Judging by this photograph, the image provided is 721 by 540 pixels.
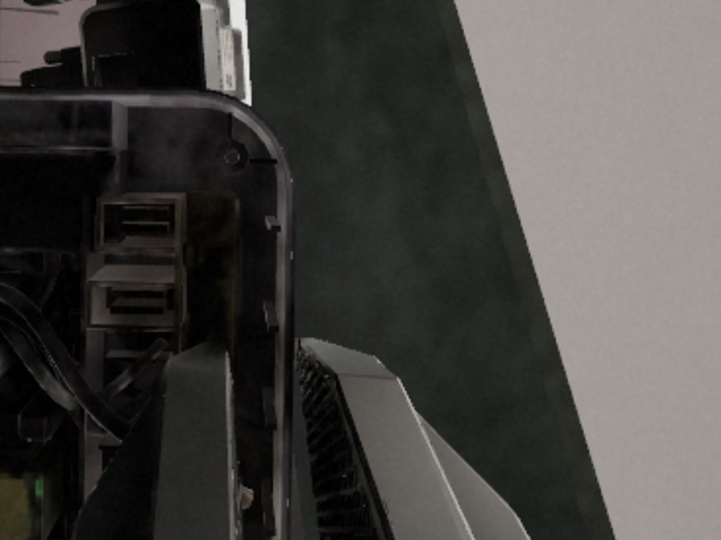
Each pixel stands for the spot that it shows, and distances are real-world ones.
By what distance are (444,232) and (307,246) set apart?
0.229m

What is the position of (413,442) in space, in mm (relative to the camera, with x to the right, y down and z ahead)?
(4, 15, 65)

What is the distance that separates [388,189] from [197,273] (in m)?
0.445

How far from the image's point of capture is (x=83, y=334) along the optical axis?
0.091 meters

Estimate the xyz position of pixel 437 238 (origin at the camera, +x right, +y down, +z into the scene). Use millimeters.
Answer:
(48, -28, 488)

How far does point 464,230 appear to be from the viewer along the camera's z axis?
1.515ft

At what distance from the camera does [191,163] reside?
10.2cm

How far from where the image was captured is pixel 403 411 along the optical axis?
0.069 metres

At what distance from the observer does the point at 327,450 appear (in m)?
0.077

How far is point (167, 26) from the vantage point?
0.158 m

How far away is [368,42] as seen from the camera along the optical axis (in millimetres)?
544

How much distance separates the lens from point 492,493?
0.232ft

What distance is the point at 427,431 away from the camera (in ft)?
0.256

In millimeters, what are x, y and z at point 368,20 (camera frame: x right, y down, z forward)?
(3, -224, 542)
